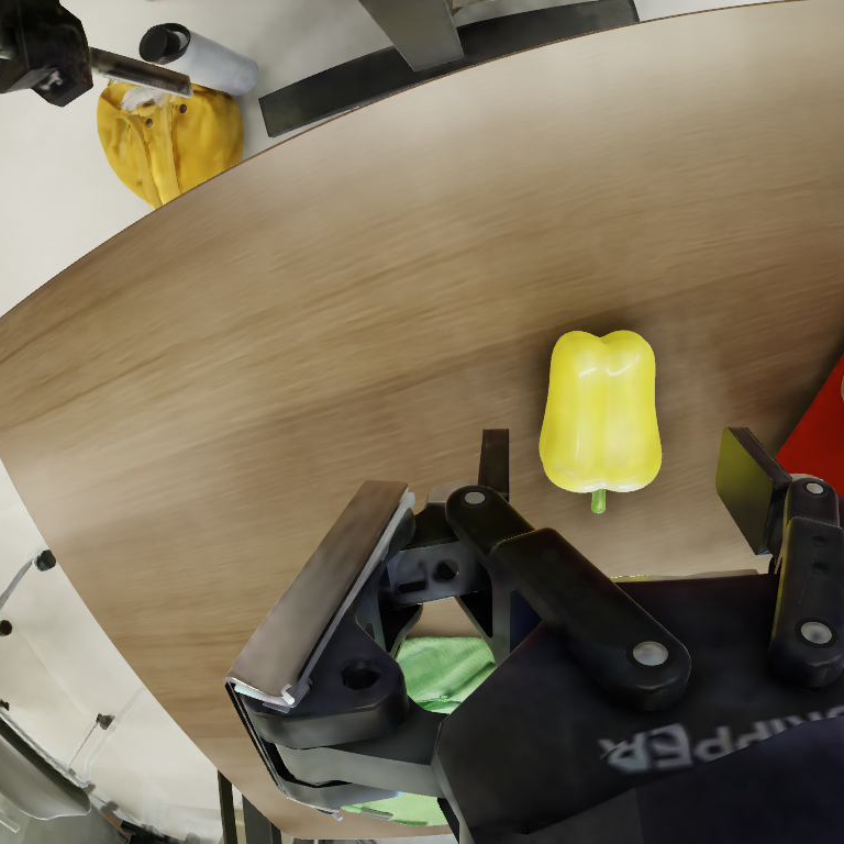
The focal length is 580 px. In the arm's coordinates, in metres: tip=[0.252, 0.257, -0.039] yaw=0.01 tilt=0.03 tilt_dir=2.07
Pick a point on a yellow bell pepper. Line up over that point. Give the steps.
Yellow bell pepper: pixel (612, 381)
Where the gripper would land: (602, 418)
Gap right in the image: about 0.004 m
Gap up in the image: about 0.012 m
Image right, in the arm's axes = (cos(yaw), sin(yaw)) = (cos(0.01), sin(0.01)) = (1.000, 0.010)
Image up, in the arm's axes = (-sin(yaw), cos(yaw)) = (-0.010, 1.000)
Move = gap right * image right + gap up * image up = 0.004 * (1.000, 0.010) + 0.012 * (-0.010, 1.000) = (0.004, 0.012) m
Goal = tip + move = (0.252, 0.257) + (0.004, 0.012) = (0.256, 0.269) m
Distance to move = sqrt(0.004^2 + 0.012^2) = 0.013 m
Lined up before moving (within 0.02 m)? 0.013 < 0.02, so yes
